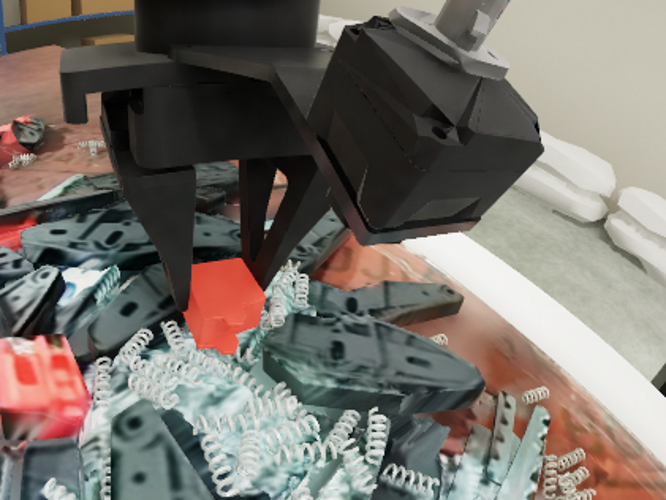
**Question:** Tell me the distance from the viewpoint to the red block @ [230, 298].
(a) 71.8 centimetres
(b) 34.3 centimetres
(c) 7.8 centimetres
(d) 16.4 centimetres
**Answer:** (d)

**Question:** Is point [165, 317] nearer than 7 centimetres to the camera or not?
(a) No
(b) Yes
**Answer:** (a)

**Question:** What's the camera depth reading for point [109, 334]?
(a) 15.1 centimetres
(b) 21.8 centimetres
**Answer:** (a)

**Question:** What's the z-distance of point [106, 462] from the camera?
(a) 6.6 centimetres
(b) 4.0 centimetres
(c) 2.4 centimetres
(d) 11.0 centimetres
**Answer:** (d)

